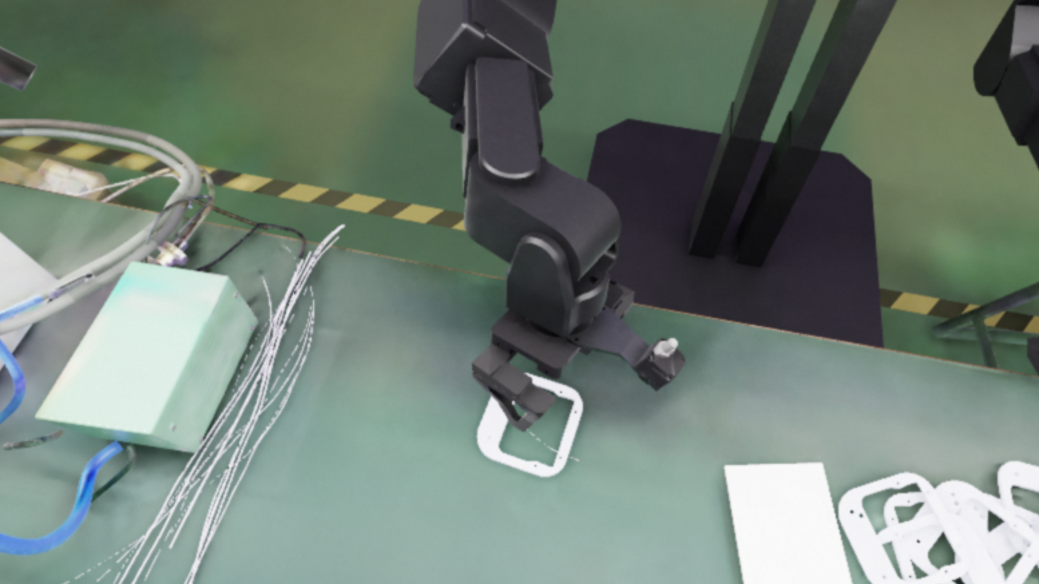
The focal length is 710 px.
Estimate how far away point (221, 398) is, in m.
0.661
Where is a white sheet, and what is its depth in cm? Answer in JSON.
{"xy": [811, 568], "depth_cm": 60.0}
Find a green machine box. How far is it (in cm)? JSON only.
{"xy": [186, 364], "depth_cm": 59.1}
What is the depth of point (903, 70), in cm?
209.2
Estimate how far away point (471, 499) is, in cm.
62.9
